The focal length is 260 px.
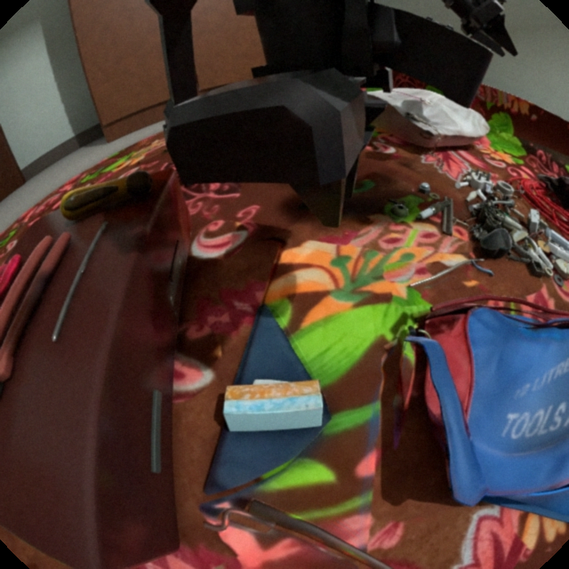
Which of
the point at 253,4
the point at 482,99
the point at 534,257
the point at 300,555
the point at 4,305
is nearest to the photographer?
the point at 253,4

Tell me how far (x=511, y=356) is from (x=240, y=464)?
0.721 feet

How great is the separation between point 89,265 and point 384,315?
260 millimetres

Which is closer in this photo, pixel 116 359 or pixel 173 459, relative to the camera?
pixel 116 359

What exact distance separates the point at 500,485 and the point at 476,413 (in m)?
0.067

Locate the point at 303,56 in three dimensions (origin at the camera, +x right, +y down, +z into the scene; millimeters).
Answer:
(8, -99, 84)

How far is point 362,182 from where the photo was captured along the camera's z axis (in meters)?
0.394

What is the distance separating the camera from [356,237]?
0.303 m

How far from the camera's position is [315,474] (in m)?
0.148

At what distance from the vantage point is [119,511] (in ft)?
0.257

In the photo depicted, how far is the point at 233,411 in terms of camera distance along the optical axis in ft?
0.495

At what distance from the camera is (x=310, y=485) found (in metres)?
0.143

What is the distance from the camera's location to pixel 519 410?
12.2 centimetres

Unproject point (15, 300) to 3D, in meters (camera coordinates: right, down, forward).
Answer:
(-0.243, 0.015, 0.148)

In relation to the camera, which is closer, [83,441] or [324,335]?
[83,441]

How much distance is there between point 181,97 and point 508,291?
511mm

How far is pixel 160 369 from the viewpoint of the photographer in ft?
0.593
